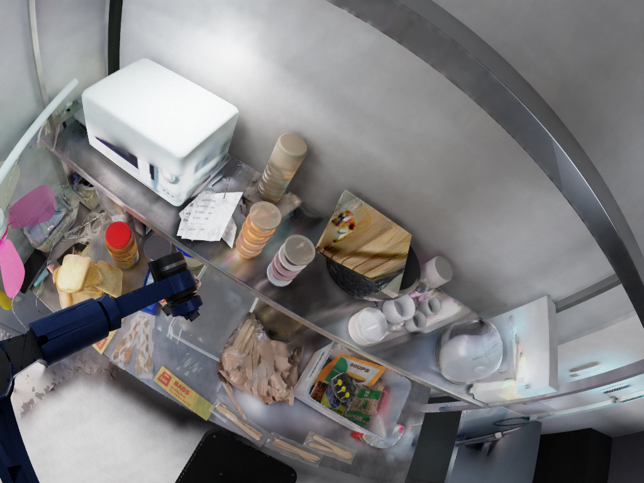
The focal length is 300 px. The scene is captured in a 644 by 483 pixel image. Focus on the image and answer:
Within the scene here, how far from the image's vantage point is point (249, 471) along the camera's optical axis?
106.0 cm

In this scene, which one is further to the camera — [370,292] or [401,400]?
[401,400]

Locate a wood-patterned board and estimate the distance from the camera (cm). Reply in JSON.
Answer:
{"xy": [360, 234], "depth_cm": 64.0}

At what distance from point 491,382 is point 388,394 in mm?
334

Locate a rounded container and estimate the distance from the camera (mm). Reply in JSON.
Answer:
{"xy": [466, 361], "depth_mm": 665}

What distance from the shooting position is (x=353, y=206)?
2.201 ft

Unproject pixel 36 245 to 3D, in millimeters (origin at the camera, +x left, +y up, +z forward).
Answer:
(880, -13, 625)

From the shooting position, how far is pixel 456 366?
68.8cm

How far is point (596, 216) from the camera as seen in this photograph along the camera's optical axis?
21.5 cm

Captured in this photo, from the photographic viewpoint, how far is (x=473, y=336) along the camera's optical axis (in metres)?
0.677

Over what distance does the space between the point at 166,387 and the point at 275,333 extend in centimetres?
38.2

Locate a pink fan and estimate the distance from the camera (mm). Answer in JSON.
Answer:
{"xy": [26, 210], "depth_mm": 415}

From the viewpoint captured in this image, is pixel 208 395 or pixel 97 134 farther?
pixel 208 395

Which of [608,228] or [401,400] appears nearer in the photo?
[608,228]

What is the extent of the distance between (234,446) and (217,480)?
193mm

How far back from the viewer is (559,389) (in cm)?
54.3

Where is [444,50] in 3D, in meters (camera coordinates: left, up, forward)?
(-0.093, 0.144, 0.182)

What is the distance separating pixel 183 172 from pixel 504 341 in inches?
37.63

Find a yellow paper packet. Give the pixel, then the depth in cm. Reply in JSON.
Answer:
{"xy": [173, 388], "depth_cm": 70.3}

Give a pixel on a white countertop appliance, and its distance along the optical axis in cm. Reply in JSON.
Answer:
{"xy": [132, 109], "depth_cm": 48.4}

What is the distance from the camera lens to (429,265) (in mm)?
726

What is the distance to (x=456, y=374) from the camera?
695 millimetres
